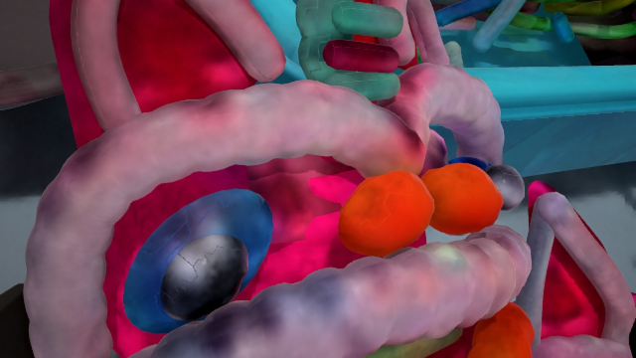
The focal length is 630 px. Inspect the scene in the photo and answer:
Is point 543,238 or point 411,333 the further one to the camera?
point 543,238

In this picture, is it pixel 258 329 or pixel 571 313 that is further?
pixel 571 313

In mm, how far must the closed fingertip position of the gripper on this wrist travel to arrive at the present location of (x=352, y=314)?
25

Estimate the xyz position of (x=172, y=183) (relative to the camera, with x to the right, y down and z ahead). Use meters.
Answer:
(-0.024, 0.001, 0.102)

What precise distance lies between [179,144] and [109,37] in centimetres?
1.8

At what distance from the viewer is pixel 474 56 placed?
0.941ft

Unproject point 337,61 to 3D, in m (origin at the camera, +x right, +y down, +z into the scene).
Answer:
(0.003, -0.019, 0.101)

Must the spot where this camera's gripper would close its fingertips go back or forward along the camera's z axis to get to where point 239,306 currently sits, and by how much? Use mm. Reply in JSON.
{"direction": "back", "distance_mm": 22}

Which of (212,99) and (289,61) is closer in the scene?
(212,99)

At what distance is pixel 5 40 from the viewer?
0.196 m

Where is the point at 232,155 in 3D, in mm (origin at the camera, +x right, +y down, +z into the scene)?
(-12, -3, 90)

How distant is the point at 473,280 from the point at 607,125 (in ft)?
0.539

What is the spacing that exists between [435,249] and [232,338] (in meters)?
0.032

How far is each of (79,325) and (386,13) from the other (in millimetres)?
67

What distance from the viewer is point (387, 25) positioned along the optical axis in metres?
0.103

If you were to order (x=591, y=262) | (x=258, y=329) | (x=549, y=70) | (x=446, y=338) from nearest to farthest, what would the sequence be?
(x=258, y=329) < (x=446, y=338) < (x=591, y=262) < (x=549, y=70)

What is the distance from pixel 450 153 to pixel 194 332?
0.133 m

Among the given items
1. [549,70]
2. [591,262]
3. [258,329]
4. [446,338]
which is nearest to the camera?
[258,329]

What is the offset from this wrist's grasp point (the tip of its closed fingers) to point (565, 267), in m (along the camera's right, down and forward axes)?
(0.055, -0.001, 0.046)

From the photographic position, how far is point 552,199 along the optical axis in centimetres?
14.2

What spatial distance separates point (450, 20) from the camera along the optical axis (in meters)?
0.243

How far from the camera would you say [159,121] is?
87 mm

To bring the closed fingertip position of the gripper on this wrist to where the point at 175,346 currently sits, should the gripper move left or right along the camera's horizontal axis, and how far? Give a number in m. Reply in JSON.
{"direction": "left", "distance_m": 0.023}

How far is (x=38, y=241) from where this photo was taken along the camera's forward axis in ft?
0.292

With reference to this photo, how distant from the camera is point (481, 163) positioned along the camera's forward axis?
12.7 centimetres

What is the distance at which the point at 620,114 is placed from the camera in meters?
0.224

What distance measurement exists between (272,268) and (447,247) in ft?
0.088
